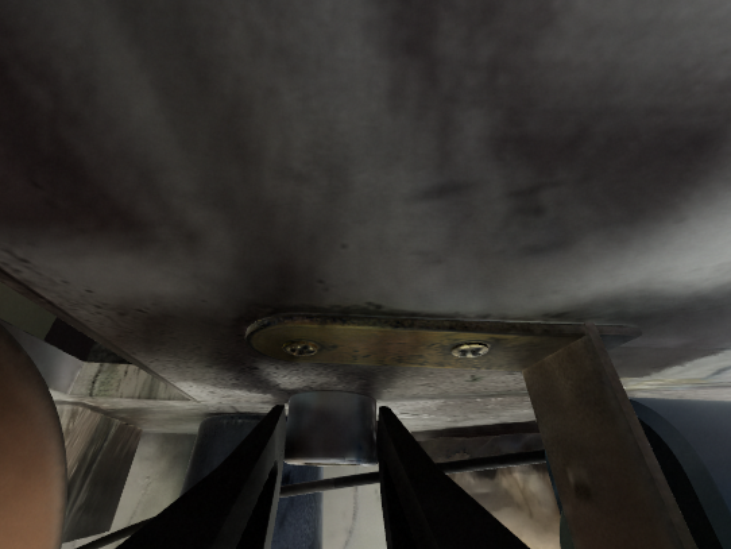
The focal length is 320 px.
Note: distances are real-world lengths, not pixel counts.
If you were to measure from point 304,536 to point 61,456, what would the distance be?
9.0cm

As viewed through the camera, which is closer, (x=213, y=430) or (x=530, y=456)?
(x=530, y=456)

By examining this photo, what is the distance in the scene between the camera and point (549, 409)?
2.72 inches

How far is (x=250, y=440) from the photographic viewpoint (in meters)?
0.074

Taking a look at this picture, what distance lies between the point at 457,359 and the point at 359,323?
0.027 meters

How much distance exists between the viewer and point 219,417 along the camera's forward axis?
13.5cm

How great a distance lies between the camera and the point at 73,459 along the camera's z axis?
0.116 m

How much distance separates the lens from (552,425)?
0.223ft

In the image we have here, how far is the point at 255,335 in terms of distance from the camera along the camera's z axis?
0.193 feet

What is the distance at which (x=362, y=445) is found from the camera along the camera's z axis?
0.311 feet

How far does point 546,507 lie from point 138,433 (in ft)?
0.657

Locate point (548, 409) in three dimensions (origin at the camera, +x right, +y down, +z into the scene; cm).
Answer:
(3.7, 2.9, 6.9)

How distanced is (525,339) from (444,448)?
5.22 inches

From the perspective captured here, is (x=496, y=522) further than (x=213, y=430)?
No

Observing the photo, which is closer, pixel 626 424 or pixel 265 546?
pixel 626 424

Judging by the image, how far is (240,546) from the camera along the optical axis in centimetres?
7.4

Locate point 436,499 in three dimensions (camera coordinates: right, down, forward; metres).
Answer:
(0.012, 0.041, 0.058)
